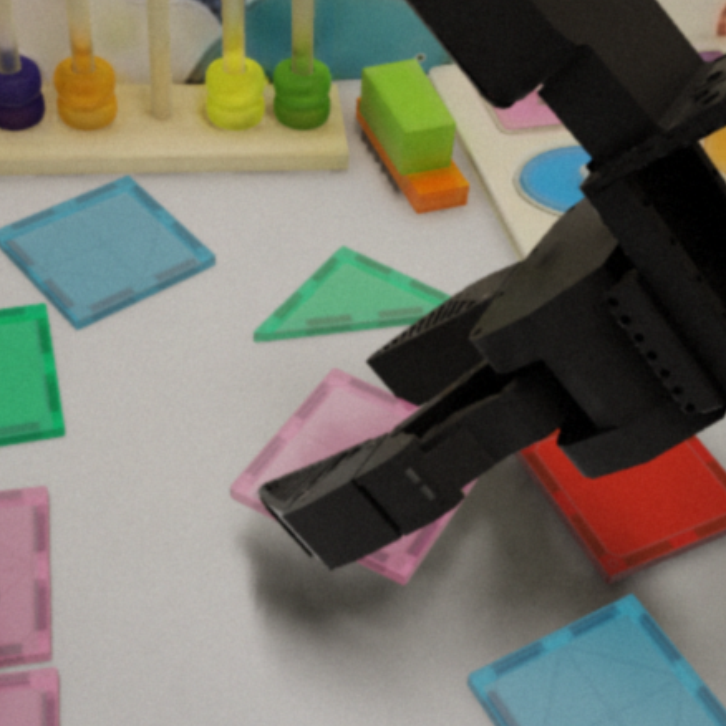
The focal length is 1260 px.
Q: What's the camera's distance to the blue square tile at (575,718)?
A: It's about 436 millimetres away.
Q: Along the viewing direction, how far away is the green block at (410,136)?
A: The green block at (410,136) sits about 615 millimetres away.
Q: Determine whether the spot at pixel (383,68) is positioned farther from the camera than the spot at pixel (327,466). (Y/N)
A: Y.
